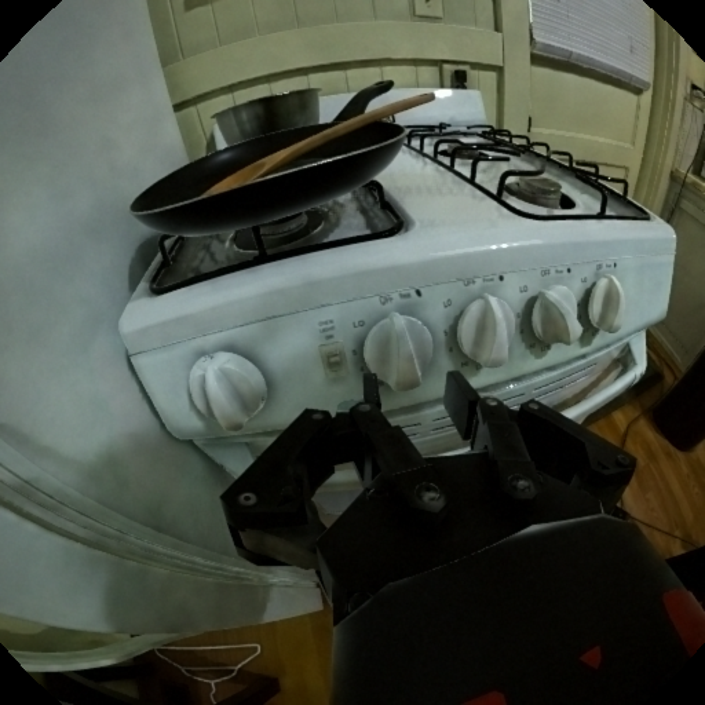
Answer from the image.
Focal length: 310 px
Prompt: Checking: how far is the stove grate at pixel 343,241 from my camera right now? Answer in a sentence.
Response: The distance from the camera to the stove grate at pixel 343,241 is 22.4 centimeters.

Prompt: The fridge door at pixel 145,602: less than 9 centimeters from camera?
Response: no

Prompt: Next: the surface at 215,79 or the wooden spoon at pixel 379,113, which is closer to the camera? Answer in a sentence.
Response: Of the surface at 215,79 and the wooden spoon at pixel 379,113, nearest the camera position is the wooden spoon at pixel 379,113.

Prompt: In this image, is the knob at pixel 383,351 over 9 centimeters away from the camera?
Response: yes

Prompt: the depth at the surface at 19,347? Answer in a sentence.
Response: From the look of it, the surface at 19,347 is 13.2 centimeters from the camera.

